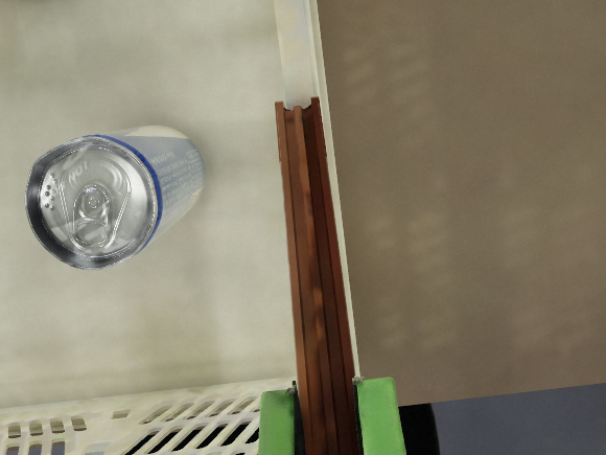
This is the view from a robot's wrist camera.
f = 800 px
the surface at (459,448) depth = 139.4 cm
the surface at (105,158) depth = 30.7 cm
the surface at (544,38) depth = 43.0 cm
the can at pixel (77,204) depth = 30.8 cm
